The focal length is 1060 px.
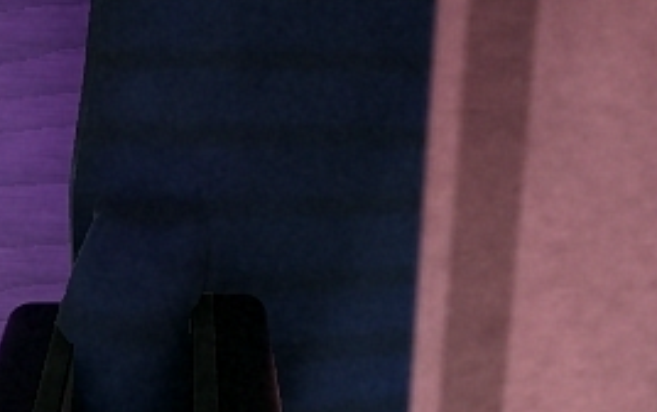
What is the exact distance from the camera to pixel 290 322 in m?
0.099

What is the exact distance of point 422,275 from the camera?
108mm

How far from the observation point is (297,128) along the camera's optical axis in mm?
97

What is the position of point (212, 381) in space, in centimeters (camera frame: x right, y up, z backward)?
(-0.8, -1.2, -7.3)

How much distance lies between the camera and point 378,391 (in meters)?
0.108

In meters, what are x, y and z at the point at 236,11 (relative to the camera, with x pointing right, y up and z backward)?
(-0.009, 0.018, -0.098)

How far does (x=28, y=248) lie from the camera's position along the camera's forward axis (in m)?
0.131

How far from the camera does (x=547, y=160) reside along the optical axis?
11.3cm

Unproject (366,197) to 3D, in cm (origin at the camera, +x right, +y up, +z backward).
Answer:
(0.3, 0.1, -10.2)

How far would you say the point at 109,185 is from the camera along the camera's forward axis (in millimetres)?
91

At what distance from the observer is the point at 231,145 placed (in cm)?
9.3

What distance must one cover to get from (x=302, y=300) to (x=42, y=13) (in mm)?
48

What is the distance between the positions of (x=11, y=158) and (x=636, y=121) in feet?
0.233

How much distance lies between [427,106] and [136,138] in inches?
1.16

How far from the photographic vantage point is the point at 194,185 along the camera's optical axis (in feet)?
0.298
